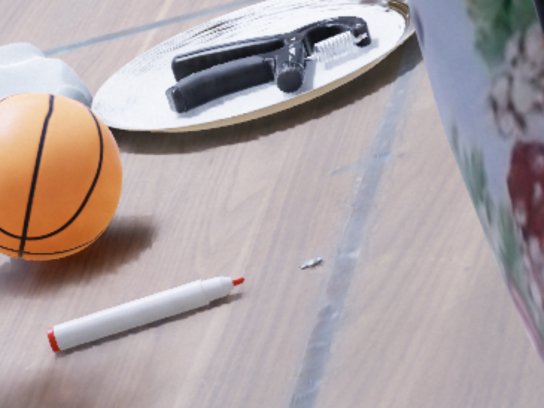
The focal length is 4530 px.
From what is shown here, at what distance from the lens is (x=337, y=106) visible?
3.19m

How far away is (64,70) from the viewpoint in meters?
3.35

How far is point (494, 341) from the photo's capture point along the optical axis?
2.68 m

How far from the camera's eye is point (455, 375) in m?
2.65

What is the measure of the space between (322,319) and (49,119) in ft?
1.03

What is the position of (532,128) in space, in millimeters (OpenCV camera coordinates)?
(130, -38, 2260)

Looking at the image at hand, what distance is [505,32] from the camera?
2246mm

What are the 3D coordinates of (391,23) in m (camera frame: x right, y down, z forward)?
(0.088, -0.133, 3.321)

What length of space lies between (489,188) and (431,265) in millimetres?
618

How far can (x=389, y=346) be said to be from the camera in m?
2.73

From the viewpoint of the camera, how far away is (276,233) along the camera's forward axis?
9.803 feet

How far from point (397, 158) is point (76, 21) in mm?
625

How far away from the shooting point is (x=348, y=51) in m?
3.28

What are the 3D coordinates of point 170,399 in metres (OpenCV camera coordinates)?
(-0.062, 0.120, 2.768)

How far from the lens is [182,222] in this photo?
10.072 ft
